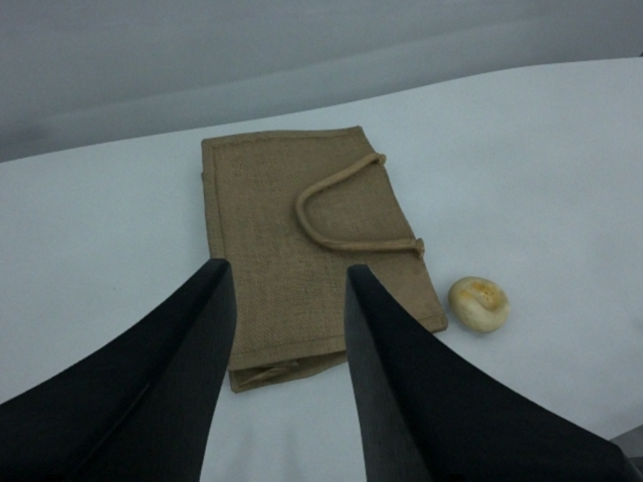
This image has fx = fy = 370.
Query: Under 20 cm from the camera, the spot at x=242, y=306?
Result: no
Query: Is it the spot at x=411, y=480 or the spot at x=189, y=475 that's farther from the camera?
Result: spot at x=189, y=475
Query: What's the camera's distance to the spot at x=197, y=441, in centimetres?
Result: 7.6
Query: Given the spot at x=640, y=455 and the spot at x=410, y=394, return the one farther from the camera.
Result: spot at x=640, y=455
